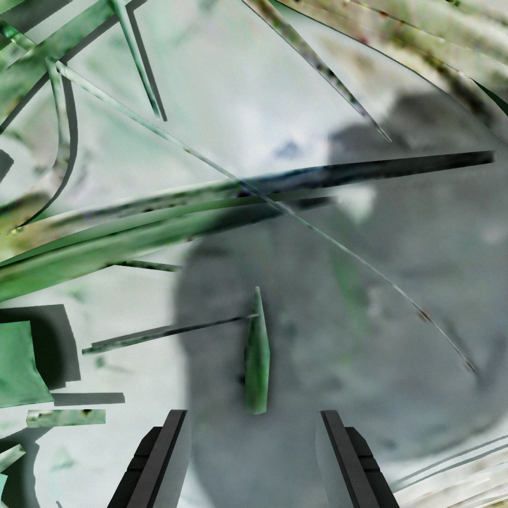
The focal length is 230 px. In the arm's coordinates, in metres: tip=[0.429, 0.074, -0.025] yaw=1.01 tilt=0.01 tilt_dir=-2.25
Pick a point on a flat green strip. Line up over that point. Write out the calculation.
Flat green strip: pixel (260, 378)
Going straight down, the gripper lands at: (254, 363)
Offset right in the picture: about 0.004 m
Offset up in the picture: about -0.010 m
Picture right, in the arm's axes = (cos(yaw), sin(yaw)) = (cos(1.01), sin(1.01)) = (0.532, 0.847)
Picture up, in the arm's axes = (-sin(yaw), cos(yaw)) = (-0.847, 0.532)
Move = offset right * picture right + offset up * picture up = 0.004 * (0.532, 0.847) + (-0.010) * (-0.847, 0.532) = (0.011, -0.002) m
Target = tip + move = (0.429, 0.074) + (0.011, -0.002) = (0.440, 0.072) m
Length of the move = sqrt(0.011^2 + (-0.002)^2) = 0.011 m
Already lined up (within 0.02 m)? 0.011 < 0.02, so yes
